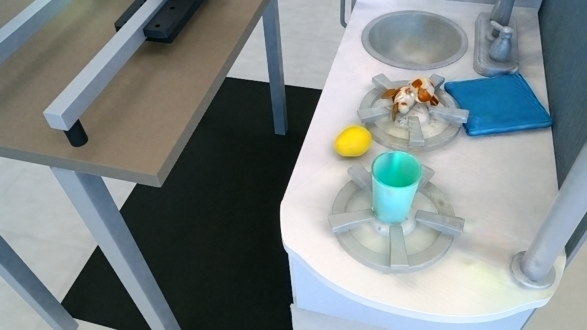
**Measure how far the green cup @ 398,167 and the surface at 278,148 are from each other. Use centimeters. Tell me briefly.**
82.7cm or so.

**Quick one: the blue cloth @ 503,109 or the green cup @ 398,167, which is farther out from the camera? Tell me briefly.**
The blue cloth, I'd say.

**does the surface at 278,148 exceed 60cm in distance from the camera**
yes

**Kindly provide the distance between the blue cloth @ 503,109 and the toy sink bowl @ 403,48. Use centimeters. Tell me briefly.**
~24.9cm

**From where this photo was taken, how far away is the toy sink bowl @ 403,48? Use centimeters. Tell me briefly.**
Roughly 82.3cm from the viewpoint.

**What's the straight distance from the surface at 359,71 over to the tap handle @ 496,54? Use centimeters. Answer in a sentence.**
They're about 19.0cm apart.

